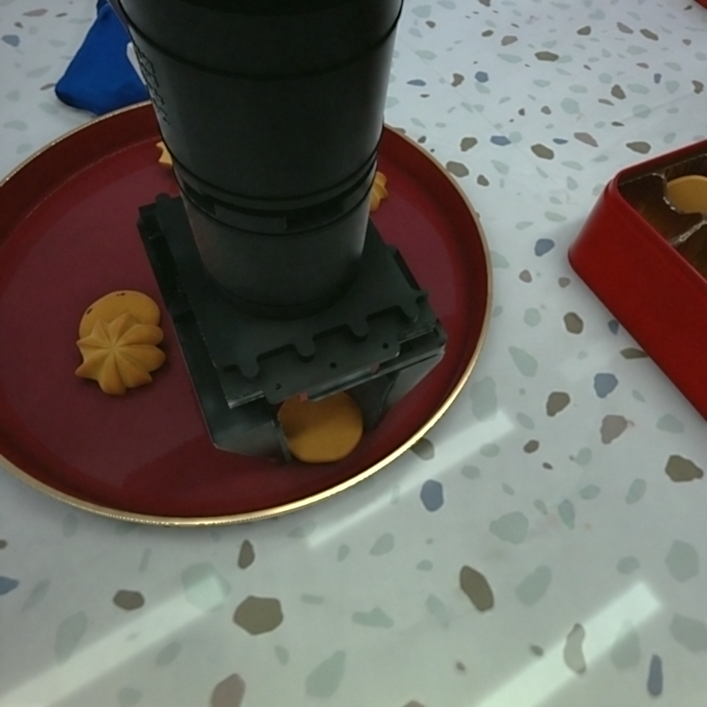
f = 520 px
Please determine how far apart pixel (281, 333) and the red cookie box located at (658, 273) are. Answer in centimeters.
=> 21.6 centimetres
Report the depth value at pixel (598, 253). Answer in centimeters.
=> 31.2 centimetres
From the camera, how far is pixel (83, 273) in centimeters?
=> 31.4 centimetres
